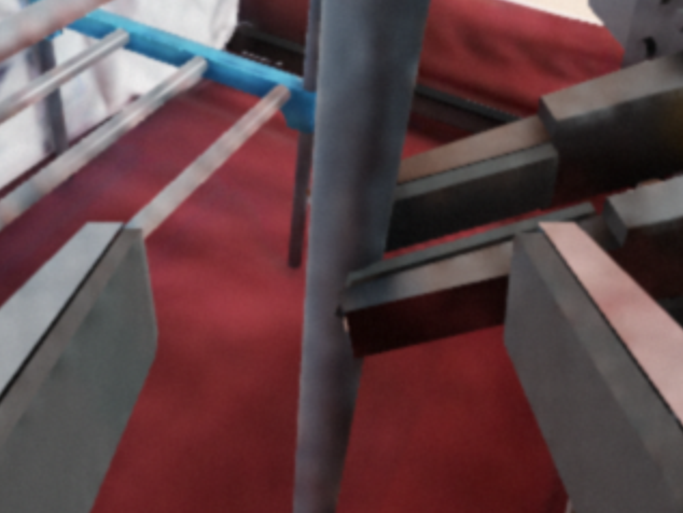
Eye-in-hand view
**Question:** I'd like the distance from the camera to the rod @ (352, 203). (Unit: inches) Leave out the unit.
**Answer:** 4.0

**Question:** For this photo, is the surface at (113, 173) or the surface at (500, 169) closer to the camera?
**Answer:** surface at (500, 169)

**Question:** Please determine whether the surface at (274, 436) is closer to the camera than the surface at (403, 95).
**Answer:** No

**Question:** The surface at (253, 425) and the surface at (207, 167): which of them is farther from the lens?
**Answer:** surface at (253, 425)

**Question:** Depth to the surface at (492, 354), please. (Unit: inches) Leave out the unit.
**Answer:** 24.4

**Question:** How much distance lies between the surface at (274, 436) and the rod @ (352, 203), point to point, in inches? Leave out the unit.
**Answer:** 17.8

